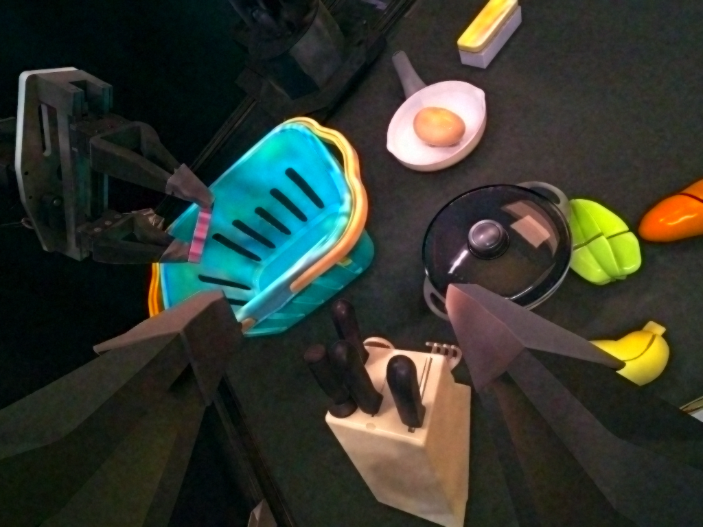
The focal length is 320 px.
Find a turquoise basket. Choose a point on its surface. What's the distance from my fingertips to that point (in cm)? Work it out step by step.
Where the fingertips would meet: at (345, 296), depth ~ 10.2 cm
Turquoise basket: at (296, 283), depth ~ 28.5 cm
Ahead = object depth - fingertip depth = 28.5 - 10.2 = 18.3 cm
Right of the fingertips ~ -4.7 cm
Down from the fingertips ~ 0.7 cm
Total distance = sqrt(ahead**2 + right**2 + down**2) = sqrt(18.3**2 + (-4.7)**2 + 0.7**2) = 18.9 cm
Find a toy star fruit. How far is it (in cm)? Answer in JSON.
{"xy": [615, 252], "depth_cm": 25.8}
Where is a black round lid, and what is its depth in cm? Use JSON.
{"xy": [504, 248], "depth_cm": 26.0}
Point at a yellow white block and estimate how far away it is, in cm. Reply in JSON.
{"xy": [476, 33], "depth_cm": 39.3}
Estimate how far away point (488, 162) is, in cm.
36.7
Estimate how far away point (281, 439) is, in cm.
38.0
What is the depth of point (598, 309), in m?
0.28
